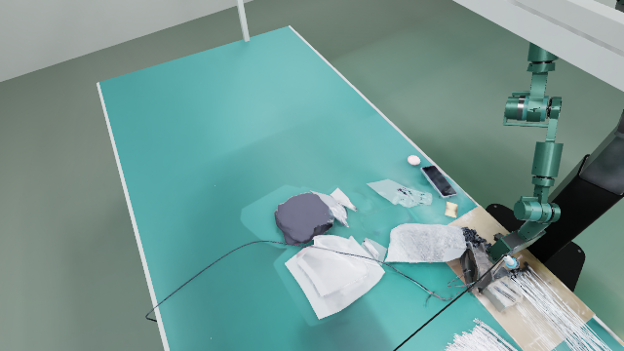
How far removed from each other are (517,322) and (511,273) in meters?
0.153

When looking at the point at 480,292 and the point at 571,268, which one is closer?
the point at 480,292

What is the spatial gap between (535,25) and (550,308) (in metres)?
0.924

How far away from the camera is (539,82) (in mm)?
870

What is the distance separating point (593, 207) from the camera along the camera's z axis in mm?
1156

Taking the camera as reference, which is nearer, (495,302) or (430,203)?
(495,302)

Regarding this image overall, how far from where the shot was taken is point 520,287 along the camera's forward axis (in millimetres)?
1096

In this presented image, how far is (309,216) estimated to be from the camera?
1.248 m

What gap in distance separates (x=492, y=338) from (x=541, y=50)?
0.808 m

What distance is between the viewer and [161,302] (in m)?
1.107

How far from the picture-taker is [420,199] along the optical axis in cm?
133.3

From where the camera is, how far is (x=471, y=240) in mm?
1196

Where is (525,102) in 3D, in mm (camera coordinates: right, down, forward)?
(561, -191, 893)

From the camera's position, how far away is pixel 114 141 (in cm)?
158.3

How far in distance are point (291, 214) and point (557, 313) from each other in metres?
0.909

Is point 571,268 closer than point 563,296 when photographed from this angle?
No

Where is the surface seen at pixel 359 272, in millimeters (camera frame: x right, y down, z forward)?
(158, 324, 1134)
